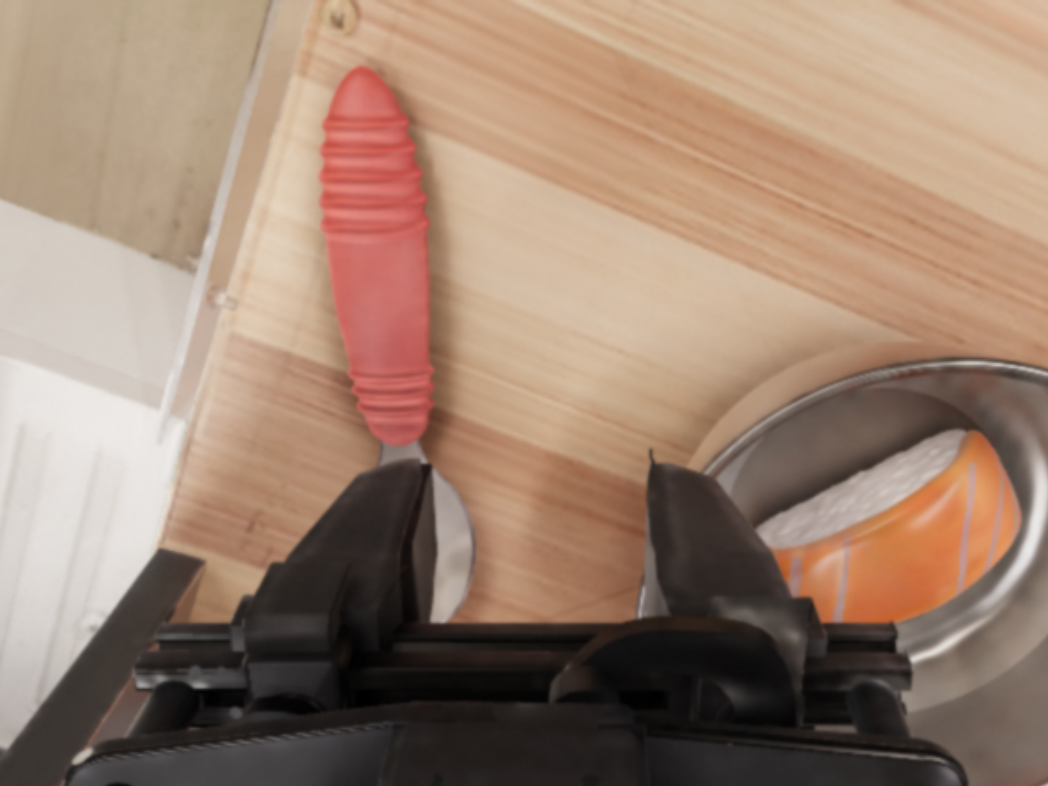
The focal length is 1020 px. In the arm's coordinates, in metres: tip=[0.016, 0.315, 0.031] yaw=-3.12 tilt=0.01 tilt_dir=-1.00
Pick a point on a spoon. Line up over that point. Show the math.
Spoon: pixel (376, 231)
Spot straight below the gripper: (549, 369)
Gap right in the image ≈ -0.035 m
Gap up in the image ≈ 0.036 m
Image right, in the arm's axes = (cos(yaw), sin(yaw)) = (cos(-3.12), sin(-3.12)) = (-1.000, -0.022)
Image up, in the arm's axes = (-sin(yaw), cos(yaw)) = (0.022, -1.000)
Move = gap right · image right + gap up · image up = -0.035 · (-1.000, -0.022) + 0.036 · (0.022, -1.000) = (0.036, -0.035) m
Goal = tip + move = (0.016, 0.315) + (0.036, -0.035) = (0.052, 0.280) m
Length of the move = √(0.036² + (-0.035)²) = 0.050 m
Lined up to begin with (within 0.02 m)? 0.050 ≥ 0.02, so no
